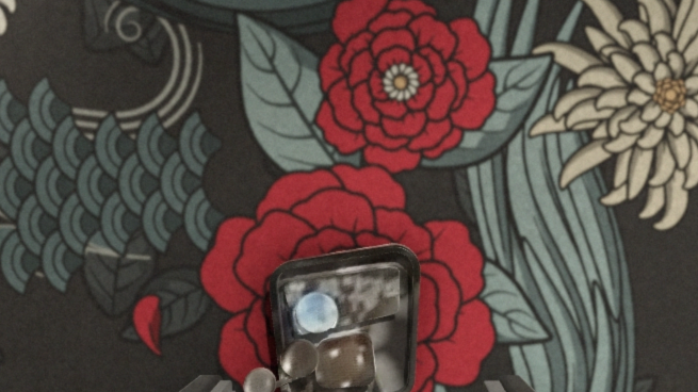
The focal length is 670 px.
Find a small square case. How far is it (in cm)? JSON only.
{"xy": [317, 304], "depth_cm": 15.6}
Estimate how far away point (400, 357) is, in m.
0.163
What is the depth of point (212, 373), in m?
0.167
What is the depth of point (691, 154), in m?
0.161
